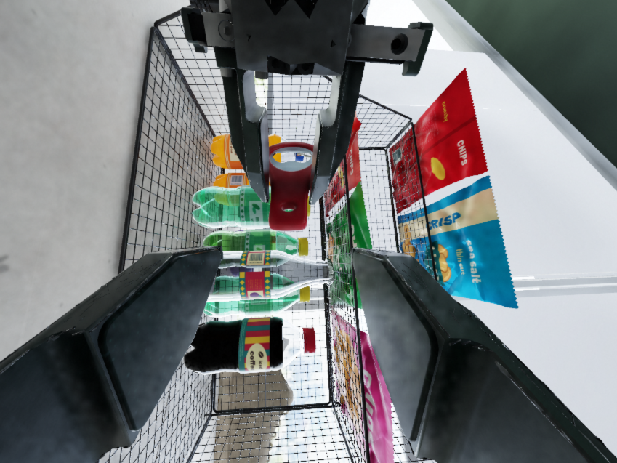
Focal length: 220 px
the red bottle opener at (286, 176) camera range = 14.0 centimetres
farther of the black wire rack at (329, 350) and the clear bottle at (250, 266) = the black wire rack
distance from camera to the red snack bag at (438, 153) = 33.7 centimetres
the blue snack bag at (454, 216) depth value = 31.8 centimetres
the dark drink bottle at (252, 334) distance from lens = 29.3 centimetres
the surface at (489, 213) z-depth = 27.3 centimetres
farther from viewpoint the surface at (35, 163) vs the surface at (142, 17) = the surface at (142, 17)
